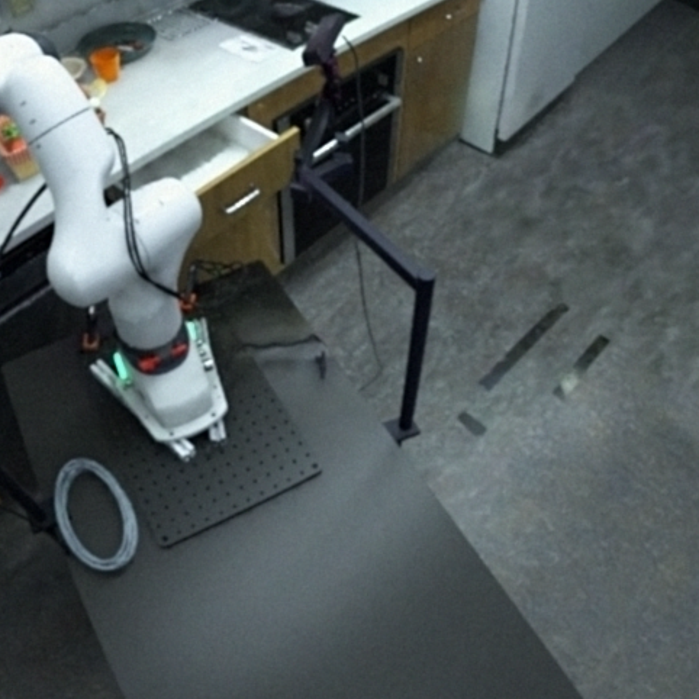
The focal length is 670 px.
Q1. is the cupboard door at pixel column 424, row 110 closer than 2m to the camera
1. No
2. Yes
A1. 1

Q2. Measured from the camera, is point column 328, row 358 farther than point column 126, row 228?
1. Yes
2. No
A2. 1

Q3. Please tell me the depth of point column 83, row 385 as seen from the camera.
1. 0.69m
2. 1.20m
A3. 2

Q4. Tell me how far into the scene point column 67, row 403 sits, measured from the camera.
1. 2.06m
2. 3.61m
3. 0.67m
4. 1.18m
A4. 4

